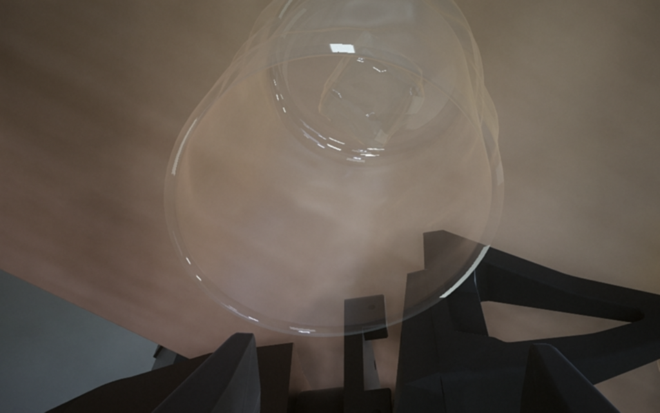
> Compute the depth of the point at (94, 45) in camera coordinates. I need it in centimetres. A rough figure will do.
about 23 cm
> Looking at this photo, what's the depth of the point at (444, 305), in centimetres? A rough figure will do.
about 20 cm
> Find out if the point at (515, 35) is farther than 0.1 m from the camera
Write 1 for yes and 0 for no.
1
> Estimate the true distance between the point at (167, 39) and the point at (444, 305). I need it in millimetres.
about 117 mm
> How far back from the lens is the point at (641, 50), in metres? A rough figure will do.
about 0.21 m
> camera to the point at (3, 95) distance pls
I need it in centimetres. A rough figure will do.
about 24 cm
